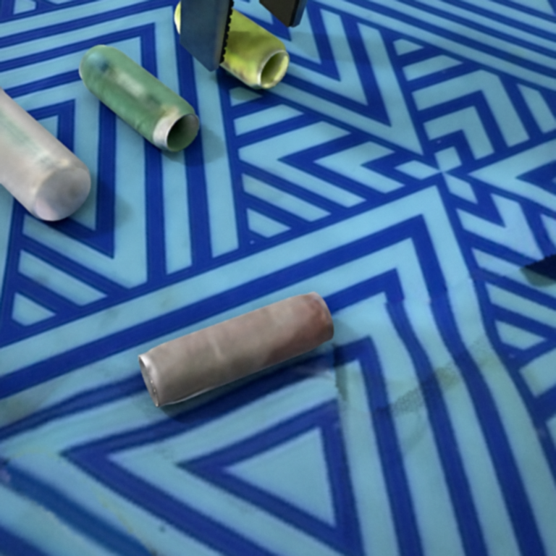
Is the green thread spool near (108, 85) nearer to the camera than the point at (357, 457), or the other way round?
the point at (357, 457)
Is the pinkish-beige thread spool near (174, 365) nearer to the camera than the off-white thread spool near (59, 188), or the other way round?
the pinkish-beige thread spool
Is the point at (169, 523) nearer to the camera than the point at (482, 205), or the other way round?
the point at (169, 523)
